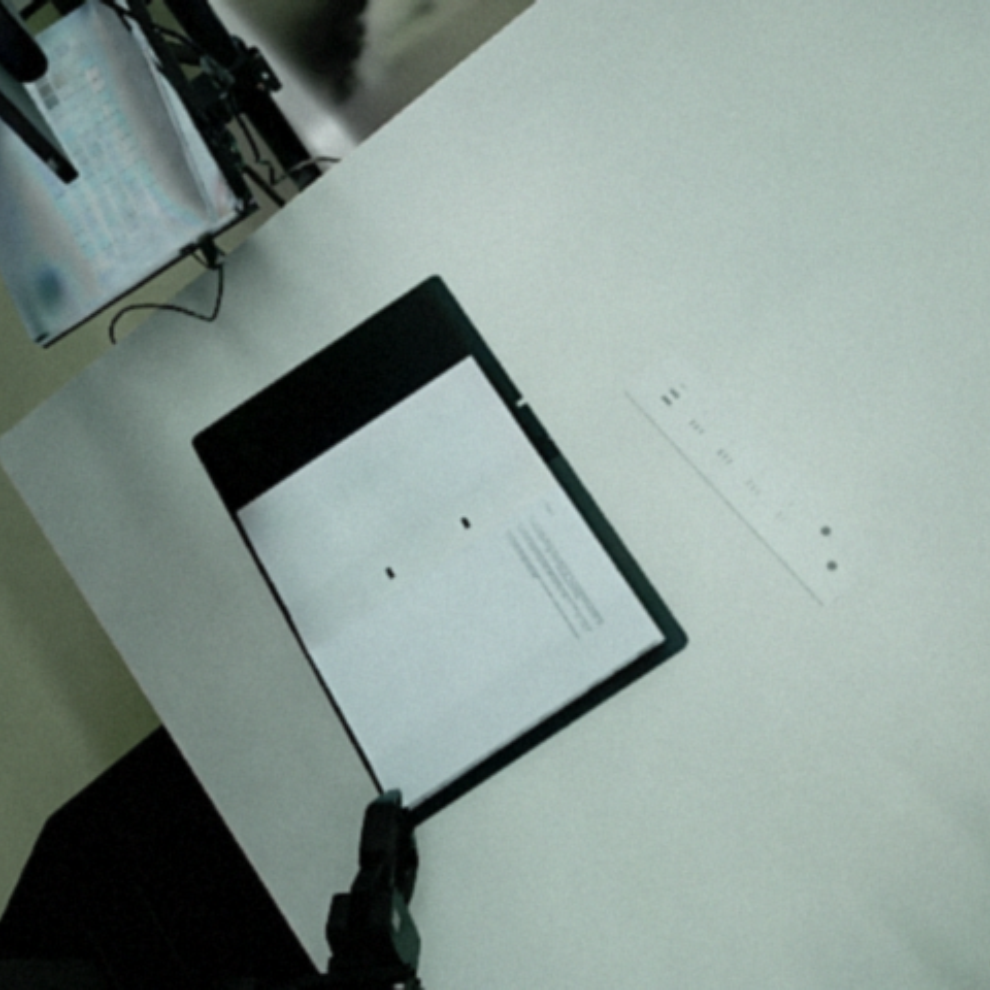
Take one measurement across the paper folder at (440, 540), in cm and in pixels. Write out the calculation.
True size ~ 32.3 cm
Opposite edges: (296, 639), (564, 457)
Size in pixels = sqrt((564 - 296)**2 + (639 - 457)**2) = 324 px
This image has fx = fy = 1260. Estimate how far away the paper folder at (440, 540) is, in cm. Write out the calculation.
Distance = focal length * true size / size in pixels = 1260 * 32.3 / 324 = 125.6 cm
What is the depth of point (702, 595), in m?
1.191
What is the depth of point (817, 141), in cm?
132.1
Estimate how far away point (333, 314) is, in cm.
138.4
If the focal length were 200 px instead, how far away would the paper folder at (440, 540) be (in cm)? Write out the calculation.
Distance = focal length * true size / size in pixels = 200 * 32.3 / 324 = 19.9 cm
